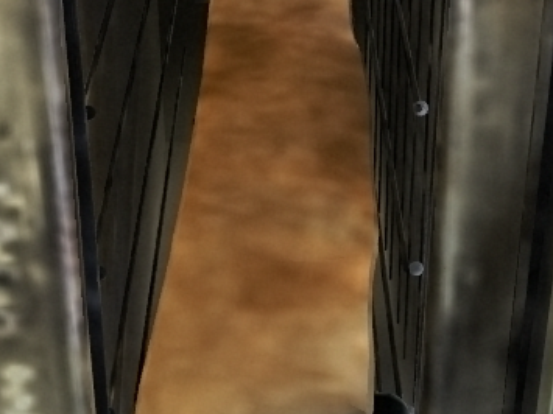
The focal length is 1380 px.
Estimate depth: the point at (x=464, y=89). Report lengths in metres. About 0.139 metres.
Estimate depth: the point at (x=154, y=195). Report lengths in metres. About 0.291 metres.
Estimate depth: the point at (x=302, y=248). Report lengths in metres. About 0.087 metres.
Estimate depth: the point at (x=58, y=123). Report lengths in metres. About 0.141 metres.
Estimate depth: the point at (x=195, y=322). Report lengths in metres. About 0.083 metres.
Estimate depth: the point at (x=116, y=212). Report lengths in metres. About 0.209 metres.
